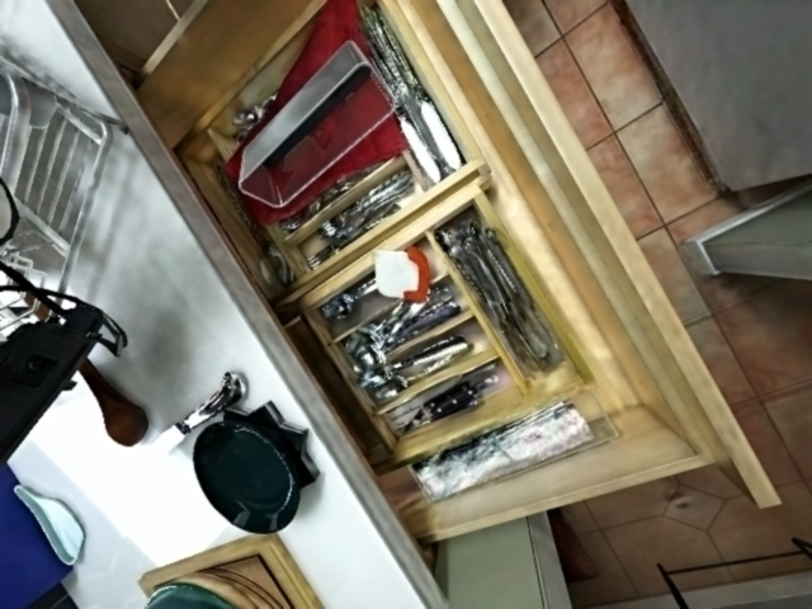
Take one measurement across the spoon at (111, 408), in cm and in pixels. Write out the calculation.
Actual span ≈ 9.9 cm
Edges: (87, 384), (141, 438)
Apparent span = √((141 − 87)² + (438 − 384)²) = 76 px
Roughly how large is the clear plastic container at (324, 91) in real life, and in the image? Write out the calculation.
Actual span ≈ 23.1 cm
Edges: (250, 196), (375, 71)
Apparent span = √((375 − 250)² + (196 − 71)²) = 177 px
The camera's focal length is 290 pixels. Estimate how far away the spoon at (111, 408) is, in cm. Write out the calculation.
Depth = focal length × actual span ÷ apparent span = 290 × 9.9 ÷ 76 = 37.8 cm
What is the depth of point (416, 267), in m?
0.390
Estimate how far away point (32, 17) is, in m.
0.298
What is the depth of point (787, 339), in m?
0.942
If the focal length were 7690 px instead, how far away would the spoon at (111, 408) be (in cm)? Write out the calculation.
Depth = focal length × actual span ÷ apparent span = 7690 × 9.9 ÷ 76 = 1001.7 cm
